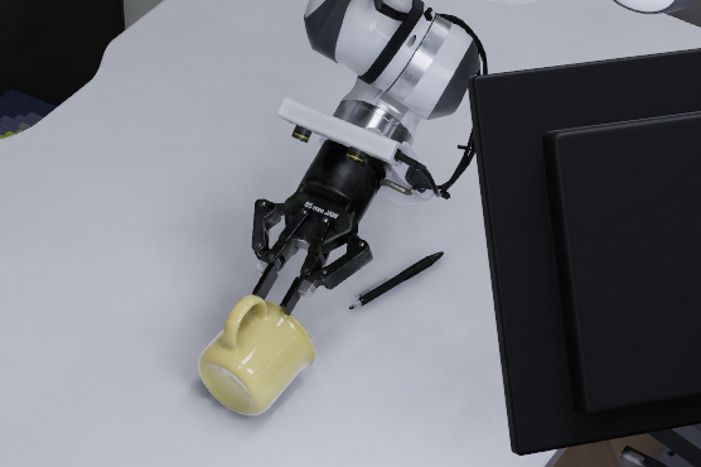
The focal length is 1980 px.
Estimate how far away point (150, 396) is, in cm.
205.0
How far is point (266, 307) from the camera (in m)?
2.004
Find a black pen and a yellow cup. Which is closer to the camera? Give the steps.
Black pen: pixel (406, 274), depth ≈ 218.9 cm
Yellow cup: pixel (252, 361), depth ≈ 197.9 cm
Compare the depths: 197.9 < 218.9
Closer to the camera: yellow cup
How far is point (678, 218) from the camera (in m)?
1.240
